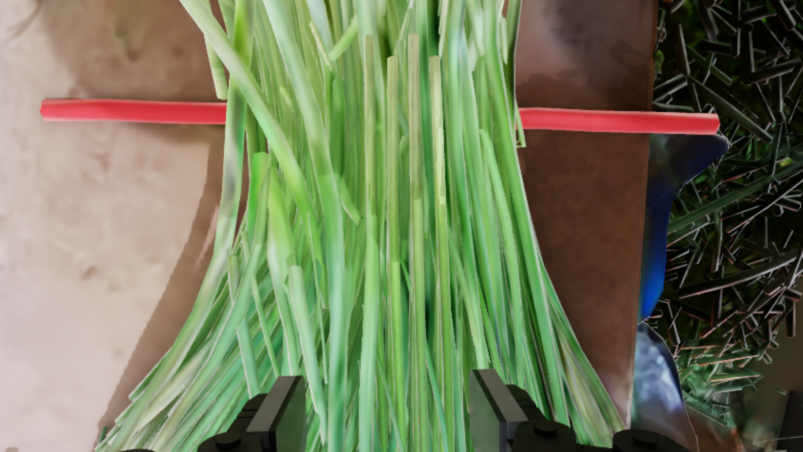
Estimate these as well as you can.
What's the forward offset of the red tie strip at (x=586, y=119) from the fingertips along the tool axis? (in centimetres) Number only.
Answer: 13
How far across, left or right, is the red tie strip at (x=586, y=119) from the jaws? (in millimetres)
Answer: right by 106
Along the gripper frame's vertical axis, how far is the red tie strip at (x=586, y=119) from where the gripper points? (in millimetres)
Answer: up by 99
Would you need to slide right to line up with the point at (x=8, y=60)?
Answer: No.
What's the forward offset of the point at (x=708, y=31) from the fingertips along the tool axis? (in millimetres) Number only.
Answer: 188
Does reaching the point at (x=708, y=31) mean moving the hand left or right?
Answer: right
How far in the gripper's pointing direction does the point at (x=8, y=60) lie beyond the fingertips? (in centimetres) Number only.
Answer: 14
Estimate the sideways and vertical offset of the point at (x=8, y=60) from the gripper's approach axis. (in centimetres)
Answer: left by 19; up by 13
